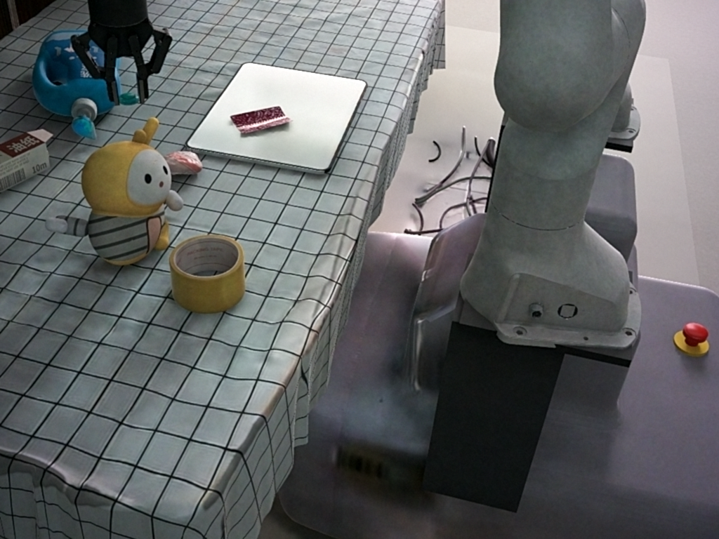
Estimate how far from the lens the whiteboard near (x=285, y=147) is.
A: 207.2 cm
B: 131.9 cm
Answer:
B
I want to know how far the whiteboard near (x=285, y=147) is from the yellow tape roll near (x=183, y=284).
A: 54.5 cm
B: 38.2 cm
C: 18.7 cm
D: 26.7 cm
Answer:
B
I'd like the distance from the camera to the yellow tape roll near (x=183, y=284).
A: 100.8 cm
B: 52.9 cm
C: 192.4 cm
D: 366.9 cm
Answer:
A
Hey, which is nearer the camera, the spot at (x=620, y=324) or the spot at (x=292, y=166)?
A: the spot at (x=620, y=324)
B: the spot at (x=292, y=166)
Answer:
A
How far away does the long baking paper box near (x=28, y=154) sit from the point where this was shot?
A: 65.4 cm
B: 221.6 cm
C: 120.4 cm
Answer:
C
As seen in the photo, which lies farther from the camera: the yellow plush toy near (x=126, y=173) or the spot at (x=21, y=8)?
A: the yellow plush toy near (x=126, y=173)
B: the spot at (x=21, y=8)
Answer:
B
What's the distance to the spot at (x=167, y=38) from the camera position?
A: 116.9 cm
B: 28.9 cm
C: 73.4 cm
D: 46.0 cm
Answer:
A
